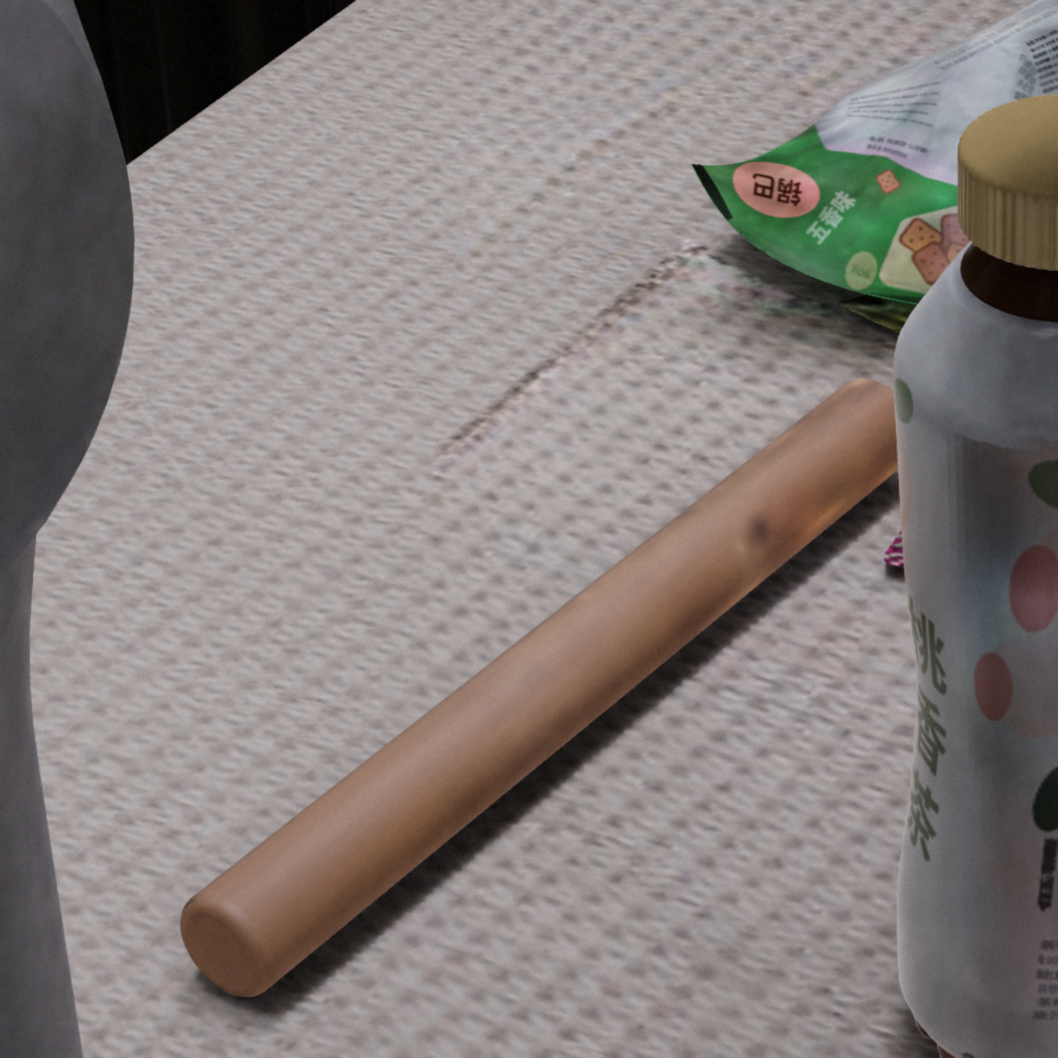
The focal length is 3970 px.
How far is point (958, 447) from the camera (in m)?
0.69
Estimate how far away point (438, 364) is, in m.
1.02
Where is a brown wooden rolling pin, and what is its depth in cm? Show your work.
Pixel: (548, 695)
Opposite edges: (515, 642), (584, 728)
Apparent span = sqrt((584 - 515)^2 + (728 - 642)^2) = 110 px
Real span: about 2.4 cm
Distance = focal length * real span / apparent span = 3970 * 2.4 / 110 = 86.6 cm
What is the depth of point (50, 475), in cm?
37.6
